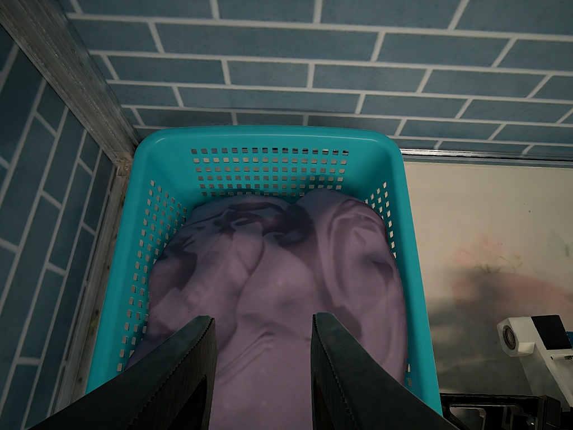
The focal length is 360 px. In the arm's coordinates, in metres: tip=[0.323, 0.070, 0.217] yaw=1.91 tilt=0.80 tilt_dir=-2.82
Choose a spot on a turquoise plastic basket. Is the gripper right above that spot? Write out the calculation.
Turquoise plastic basket: at (377, 168)
Going straight down, the gripper lands at: (274, 359)
Gap right in the picture: about 0.104 m
Gap up in the picture: about 0.185 m
Picture right, in the arm's axes = (cos(yaw), sin(yaw)) = (cos(1.91), sin(1.91)) = (-0.333, 0.943)
Picture up, in the arm's axes = (-sin(yaw), cos(yaw)) = (-0.943, -0.333)
Move = gap right * picture right + gap up * picture up = 0.104 * (-0.333, 0.943) + 0.185 * (-0.943, -0.333) = (-0.209, 0.036) m
New position = tip + move = (0.323, 0.070) + (-0.209, 0.036) = (0.114, 0.106) m
Length of the move = sqrt((-0.209)^2 + 0.036^2) = 0.212 m
Lined up (within 0.02 m)? 0.212 >= 0.02, so no
